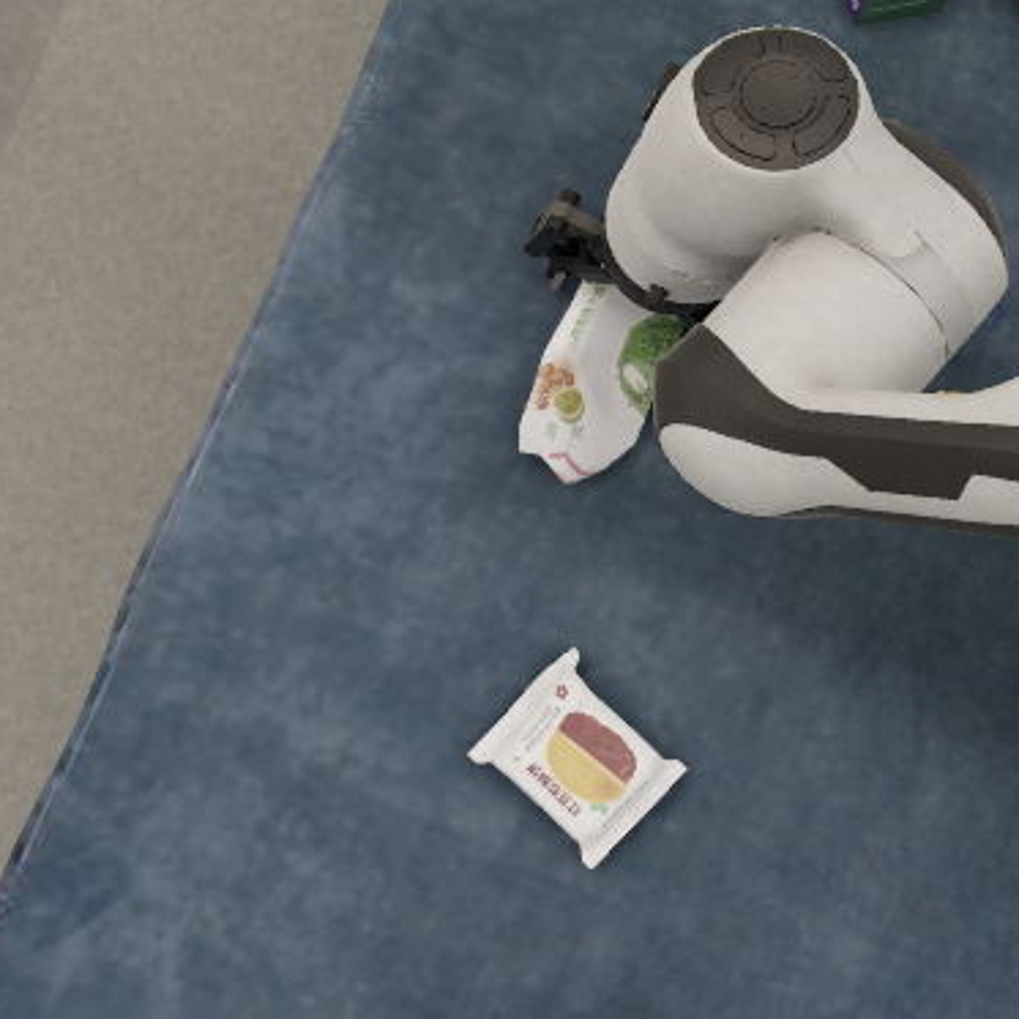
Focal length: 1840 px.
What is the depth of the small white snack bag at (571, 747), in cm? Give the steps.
Real span ≈ 9.9 cm
Endpoints: (519, 699), (644, 816)
Span in the image = √((644 − 519)² + (816 − 699)²) = 171 px
Depth = focal length × real span ÷ span in the image = 1840 × 9.9 ÷ 171 = 106.5 cm
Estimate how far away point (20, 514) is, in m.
1.891
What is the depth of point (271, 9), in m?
1.975
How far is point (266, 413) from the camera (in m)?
1.130
